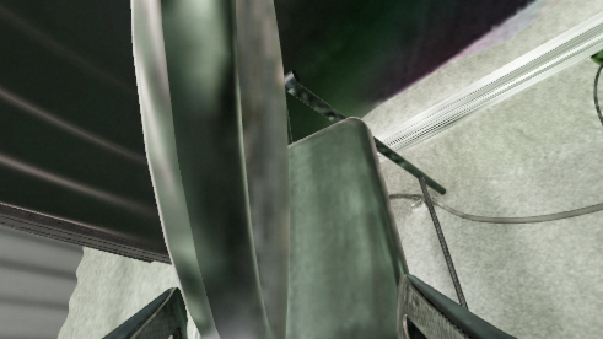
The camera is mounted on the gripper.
Prompt: move needed by the fingertips to reach the spot at (242, 103), gripper frame
Measure in centimeters.
Response: 1.4 centimeters left, 5.3 centimeters up and 3.6 centimeters forward to get there.

Prompt: How long is a straight line from the fingertips to the spot at (310, 303) (centimeters)?
Response: I estimate 32.7 centimeters.

